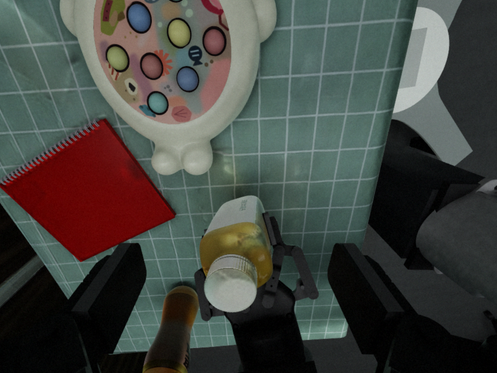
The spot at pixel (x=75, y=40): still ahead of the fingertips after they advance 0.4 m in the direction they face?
No
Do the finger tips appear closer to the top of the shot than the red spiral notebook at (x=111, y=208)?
No
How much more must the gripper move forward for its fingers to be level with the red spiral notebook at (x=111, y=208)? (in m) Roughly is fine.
0.24 m
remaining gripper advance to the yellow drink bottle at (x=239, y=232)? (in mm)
83 mm
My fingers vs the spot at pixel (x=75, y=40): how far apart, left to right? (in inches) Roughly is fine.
7 in to the left
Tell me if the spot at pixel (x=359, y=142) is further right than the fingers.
Yes
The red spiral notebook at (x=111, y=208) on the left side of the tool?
Yes
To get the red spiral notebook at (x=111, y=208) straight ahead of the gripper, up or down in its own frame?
Down
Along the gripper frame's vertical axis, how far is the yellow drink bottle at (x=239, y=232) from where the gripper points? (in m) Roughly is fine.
0.04 m down
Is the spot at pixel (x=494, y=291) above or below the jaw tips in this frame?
Below
